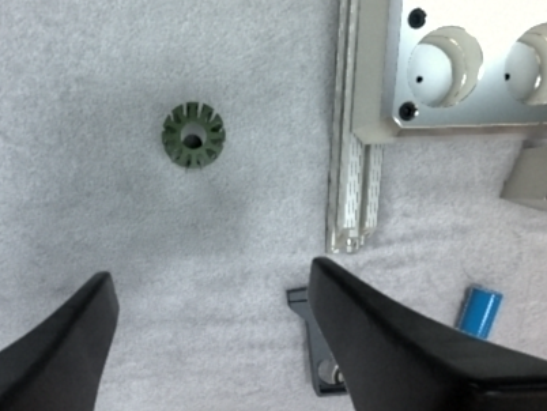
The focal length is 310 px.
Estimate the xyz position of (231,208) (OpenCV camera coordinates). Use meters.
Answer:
(-0.037, 0.005, 0.245)

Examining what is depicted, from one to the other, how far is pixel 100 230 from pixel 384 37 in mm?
218

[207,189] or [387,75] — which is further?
[207,189]

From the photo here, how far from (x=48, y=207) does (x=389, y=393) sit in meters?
0.240

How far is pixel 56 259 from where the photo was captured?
20.6 centimetres

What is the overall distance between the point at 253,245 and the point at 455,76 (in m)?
0.158

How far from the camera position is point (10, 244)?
19.6cm

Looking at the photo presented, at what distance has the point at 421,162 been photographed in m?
0.285

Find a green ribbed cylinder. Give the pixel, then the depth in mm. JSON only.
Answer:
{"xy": [211, 147], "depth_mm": 197}

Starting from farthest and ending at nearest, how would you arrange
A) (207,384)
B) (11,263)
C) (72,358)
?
(207,384) > (11,263) > (72,358)

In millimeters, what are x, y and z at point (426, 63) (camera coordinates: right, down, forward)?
(81, -79, 229)

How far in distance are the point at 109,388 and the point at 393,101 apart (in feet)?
0.956

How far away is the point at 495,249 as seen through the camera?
31.2 cm

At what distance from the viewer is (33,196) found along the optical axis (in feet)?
0.657

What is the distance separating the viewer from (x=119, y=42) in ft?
0.710

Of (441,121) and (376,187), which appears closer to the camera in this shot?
(441,121)

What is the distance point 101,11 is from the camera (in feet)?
0.696

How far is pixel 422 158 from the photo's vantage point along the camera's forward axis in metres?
0.285
